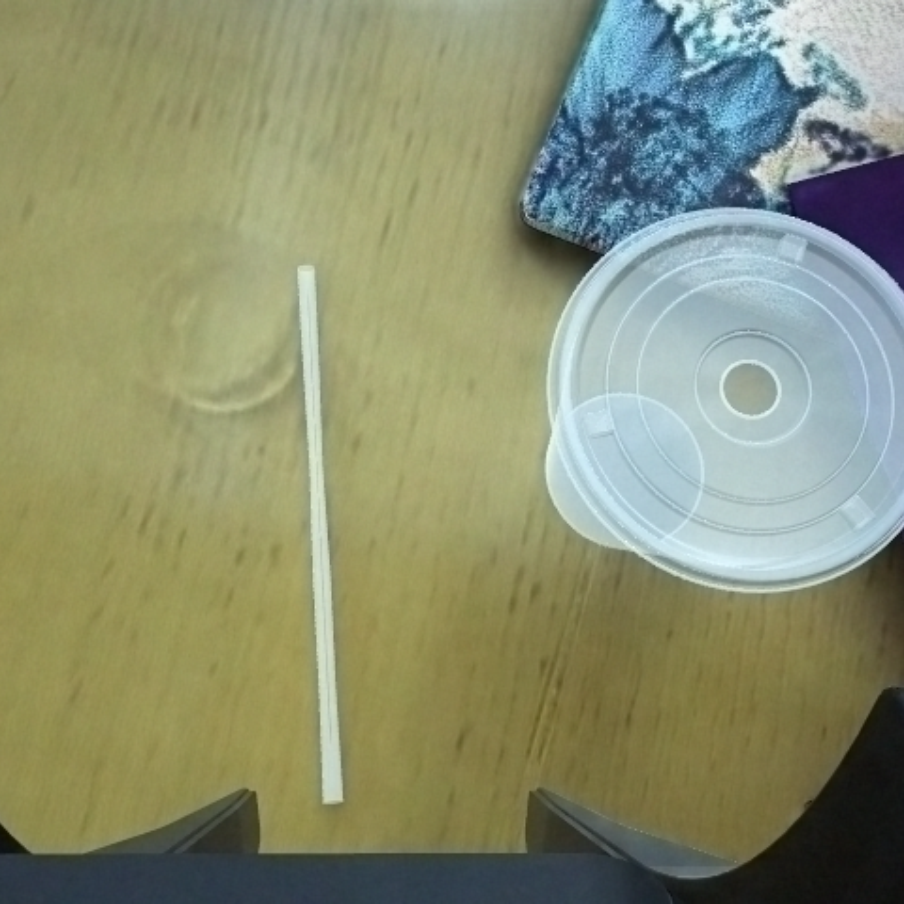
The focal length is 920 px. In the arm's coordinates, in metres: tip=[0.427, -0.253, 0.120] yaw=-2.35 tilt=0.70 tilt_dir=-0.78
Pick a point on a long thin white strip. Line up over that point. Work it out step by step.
Long thin white strip: at (326, 622)
Spot straight below the gripper: (389, 711)
Gap right in the picture ≈ -0.022 m
Gap up in the picture ≈ 0.031 m
Picture right, in the arm's axes = (cos(yaw), sin(yaw)) = (cos(-2.35), sin(-2.35)) = (-0.703, -0.711)
Picture up, in the arm's axes = (-sin(yaw), cos(yaw)) = (0.711, -0.703)
Move = gap right * picture right + gap up * picture up = -0.022 * (-0.703, -0.711) + 0.031 * (0.711, -0.703) = (0.038, -0.006) m
Target = tip + move = (0.427, -0.253) + (0.038, -0.006) = (0.465, -0.259) m
Distance to move = sqrt(0.038^2 + (-0.006)^2) = 0.038 m
Lined up to begin with (within 0.02 m)? 0.038 >= 0.02, so no
